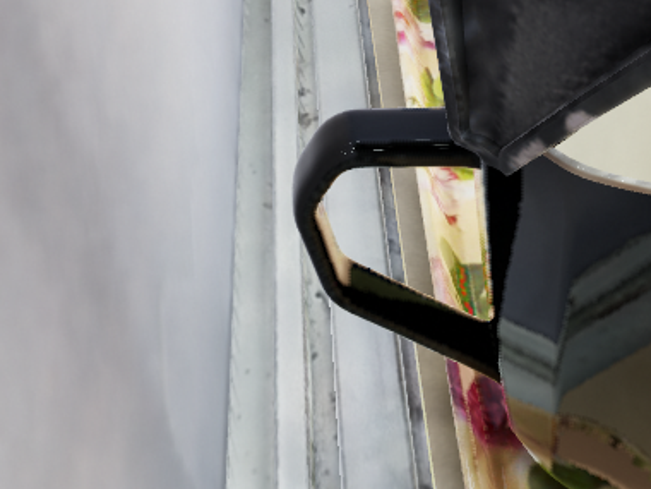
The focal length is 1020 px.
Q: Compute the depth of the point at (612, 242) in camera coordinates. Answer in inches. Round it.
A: 7
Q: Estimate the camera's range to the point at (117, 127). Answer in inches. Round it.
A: 10
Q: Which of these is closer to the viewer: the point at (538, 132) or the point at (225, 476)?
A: point at (538, 132)
